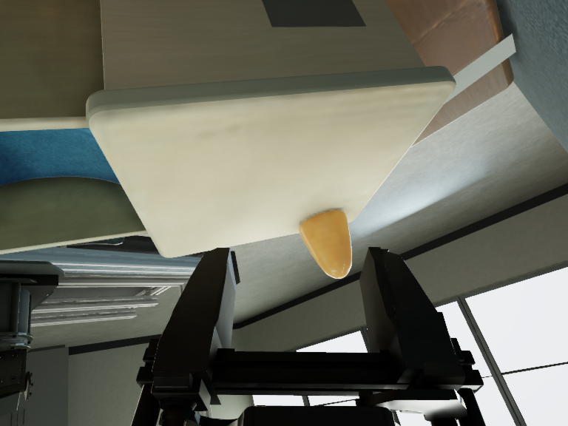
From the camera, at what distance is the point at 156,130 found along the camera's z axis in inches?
4.58

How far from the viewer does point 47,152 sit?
7.61 inches

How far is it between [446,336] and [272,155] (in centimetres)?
9.9

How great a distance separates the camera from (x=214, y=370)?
0.09 metres

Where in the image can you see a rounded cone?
[329, 256]

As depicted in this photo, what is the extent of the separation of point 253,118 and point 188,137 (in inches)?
1.01

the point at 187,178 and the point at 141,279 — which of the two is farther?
the point at 141,279

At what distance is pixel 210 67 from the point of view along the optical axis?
0.406 ft

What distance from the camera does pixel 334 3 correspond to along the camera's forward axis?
0.513ft

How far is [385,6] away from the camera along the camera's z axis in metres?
0.16

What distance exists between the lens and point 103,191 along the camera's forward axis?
22.1 centimetres

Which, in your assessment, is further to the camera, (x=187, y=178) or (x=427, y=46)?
(x=427, y=46)

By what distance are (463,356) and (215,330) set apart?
7.4 centimetres

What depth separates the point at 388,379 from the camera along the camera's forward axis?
92mm

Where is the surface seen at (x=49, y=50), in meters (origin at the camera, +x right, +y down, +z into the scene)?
(-0.096, -0.067, 0.132)

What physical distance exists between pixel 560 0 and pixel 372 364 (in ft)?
0.68

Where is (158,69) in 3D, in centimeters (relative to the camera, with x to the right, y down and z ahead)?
(-4.6, -5.3, 11.9)
